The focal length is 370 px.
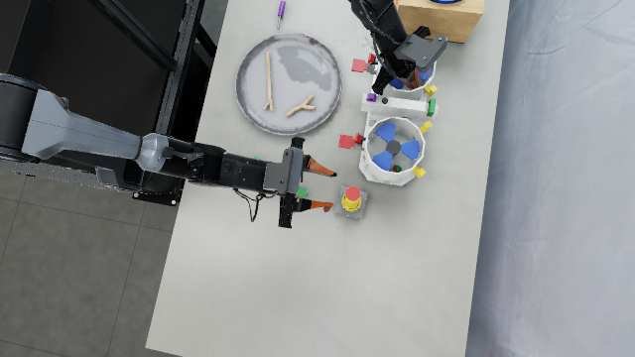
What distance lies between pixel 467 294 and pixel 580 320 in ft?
0.870

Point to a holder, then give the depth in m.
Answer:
(340,205), 0.836 m

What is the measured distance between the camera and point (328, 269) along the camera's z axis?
82.8 cm

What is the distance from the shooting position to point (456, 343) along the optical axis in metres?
0.785

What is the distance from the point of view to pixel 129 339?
157.6 centimetres

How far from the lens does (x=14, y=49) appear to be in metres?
0.917

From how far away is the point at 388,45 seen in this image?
673 millimetres

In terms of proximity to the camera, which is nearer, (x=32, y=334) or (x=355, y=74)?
(x=355, y=74)

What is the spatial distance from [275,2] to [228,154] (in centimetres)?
52.6

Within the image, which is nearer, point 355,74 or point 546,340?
point 546,340

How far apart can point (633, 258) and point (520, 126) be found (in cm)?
47.3

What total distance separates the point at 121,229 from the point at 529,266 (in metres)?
1.593

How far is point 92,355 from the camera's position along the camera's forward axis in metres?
1.578

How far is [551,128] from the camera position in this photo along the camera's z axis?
2.393 ft

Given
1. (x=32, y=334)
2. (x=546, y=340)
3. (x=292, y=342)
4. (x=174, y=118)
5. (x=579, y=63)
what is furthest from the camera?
(x=32, y=334)

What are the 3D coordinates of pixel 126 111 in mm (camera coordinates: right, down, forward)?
(-488, -171, 944)

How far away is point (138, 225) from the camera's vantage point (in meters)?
1.650

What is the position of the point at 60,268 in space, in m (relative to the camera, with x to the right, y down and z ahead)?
(-1.148, 0.400, 1.647)
